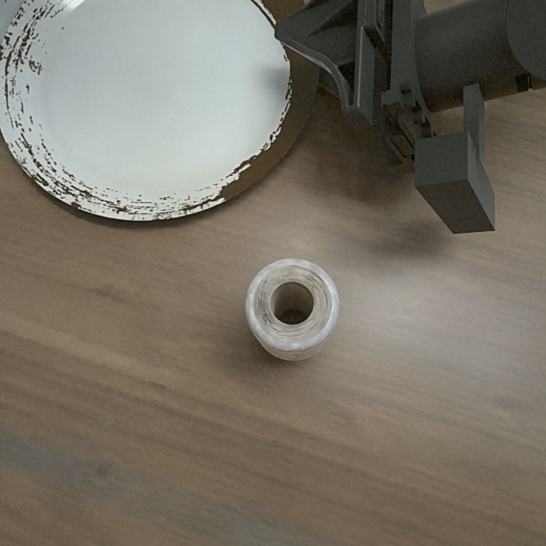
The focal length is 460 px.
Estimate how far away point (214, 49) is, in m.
0.380
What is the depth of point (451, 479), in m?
0.303
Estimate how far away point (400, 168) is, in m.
0.321
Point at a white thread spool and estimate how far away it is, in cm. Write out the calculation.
Pixel: (299, 275)
Opposite edges: (258, 273), (326, 342)
Apparent span = √((326 − 258)² + (342 − 273)²) = 97 px
Actual span ≈ 4.9 cm
Distance from the camera = focal length × actual span ÷ apparent span = 460 × 4.9 ÷ 97 = 23.2 cm
